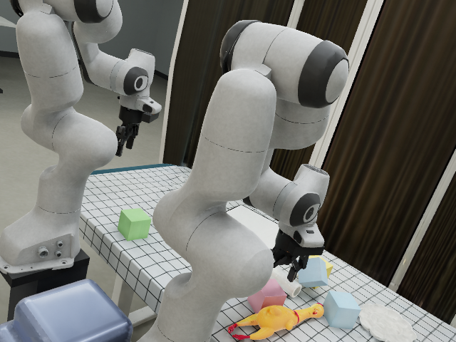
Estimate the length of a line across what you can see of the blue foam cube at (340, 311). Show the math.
True size ≈ 10.0 cm
Edges: (339, 328), (343, 292)
Size in pixels = √((343 − 339)² + (328 − 292)²) = 36 px
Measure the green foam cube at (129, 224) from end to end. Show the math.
True size ≈ 11.0 cm
Edges: (117, 226), (150, 222)
Size in pixels = √((150 − 117)² + (226 − 222)²) = 33 px
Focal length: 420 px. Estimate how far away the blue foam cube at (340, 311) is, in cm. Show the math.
Depth = focal length × true size ÷ size in pixels = 420 × 10.0 ÷ 36 = 116.7 cm
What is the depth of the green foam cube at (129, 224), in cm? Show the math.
Depth = focal length × true size ÷ size in pixels = 420 × 11.0 ÷ 33 = 140.0 cm
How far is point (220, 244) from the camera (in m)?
0.671
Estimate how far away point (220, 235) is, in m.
0.682
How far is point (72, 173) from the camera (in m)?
1.002
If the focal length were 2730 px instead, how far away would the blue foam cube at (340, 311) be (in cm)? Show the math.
Depth = focal length × true size ÷ size in pixels = 2730 × 10.0 ÷ 36 = 758.3 cm
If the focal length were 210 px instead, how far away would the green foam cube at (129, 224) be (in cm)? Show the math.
Depth = focal length × true size ÷ size in pixels = 210 × 11.0 ÷ 33 = 70.0 cm
